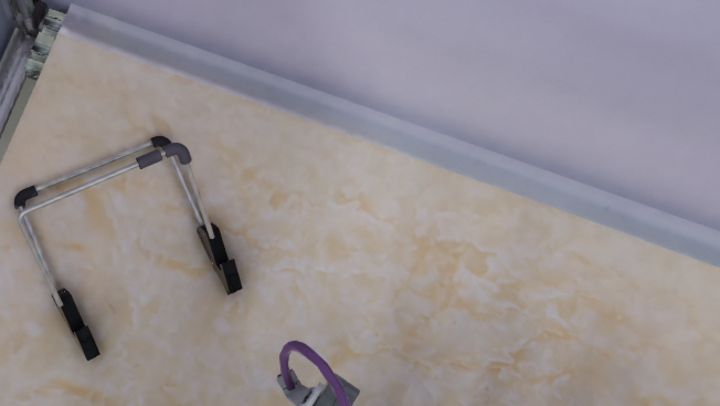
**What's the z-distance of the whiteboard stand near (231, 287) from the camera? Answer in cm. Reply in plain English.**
It's roughly 95.5cm from the lens.

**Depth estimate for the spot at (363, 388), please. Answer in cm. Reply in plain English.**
Approximately 97.7cm.

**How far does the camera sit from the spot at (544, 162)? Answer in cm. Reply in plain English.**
105.0cm from the camera.

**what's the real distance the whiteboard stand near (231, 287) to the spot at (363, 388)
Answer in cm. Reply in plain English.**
Approximately 15.9cm.

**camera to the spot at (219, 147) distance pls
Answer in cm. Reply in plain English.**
Around 101.8cm.

